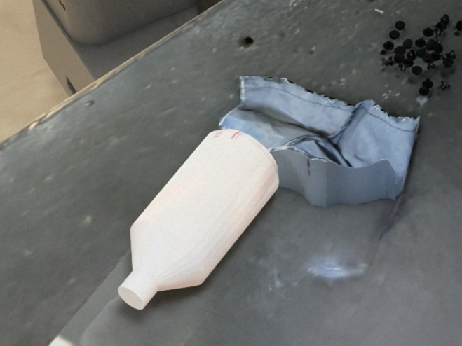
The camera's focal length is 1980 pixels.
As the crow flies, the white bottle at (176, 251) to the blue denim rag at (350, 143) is 0.25 m.
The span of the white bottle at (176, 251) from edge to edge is 0.09 m.
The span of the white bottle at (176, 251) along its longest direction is 0.17 m.
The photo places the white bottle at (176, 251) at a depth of 1.85 m.
